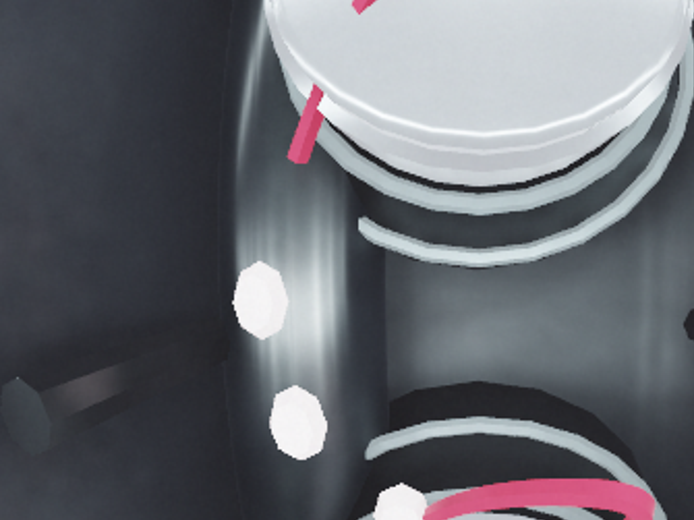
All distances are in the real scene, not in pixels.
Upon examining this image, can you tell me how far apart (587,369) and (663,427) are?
0.67 inches

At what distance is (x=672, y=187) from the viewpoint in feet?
0.23

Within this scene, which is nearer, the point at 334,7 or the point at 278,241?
the point at 334,7

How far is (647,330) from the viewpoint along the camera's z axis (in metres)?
0.07

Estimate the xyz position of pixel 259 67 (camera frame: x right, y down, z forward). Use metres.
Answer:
(-0.012, -0.025, 0.065)

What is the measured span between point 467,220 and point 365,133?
0.88 inches

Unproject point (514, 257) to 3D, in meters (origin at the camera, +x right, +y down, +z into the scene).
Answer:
(0.021, 0.000, 0.063)

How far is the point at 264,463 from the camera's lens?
6.7 cm

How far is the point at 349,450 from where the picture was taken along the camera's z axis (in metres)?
0.07

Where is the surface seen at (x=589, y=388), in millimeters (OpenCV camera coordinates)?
(38, 21, 75)

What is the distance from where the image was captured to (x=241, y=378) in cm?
6.8

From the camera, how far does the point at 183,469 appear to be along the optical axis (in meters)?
0.07

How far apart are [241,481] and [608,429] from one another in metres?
0.06

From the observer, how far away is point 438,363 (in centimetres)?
8.1

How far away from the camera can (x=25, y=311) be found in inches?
1.78

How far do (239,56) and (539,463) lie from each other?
0.221 ft

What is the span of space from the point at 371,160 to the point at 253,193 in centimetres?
1.6

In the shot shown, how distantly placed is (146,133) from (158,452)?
0.04m

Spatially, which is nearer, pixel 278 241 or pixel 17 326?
pixel 17 326

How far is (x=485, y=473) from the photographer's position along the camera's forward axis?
0.06 metres
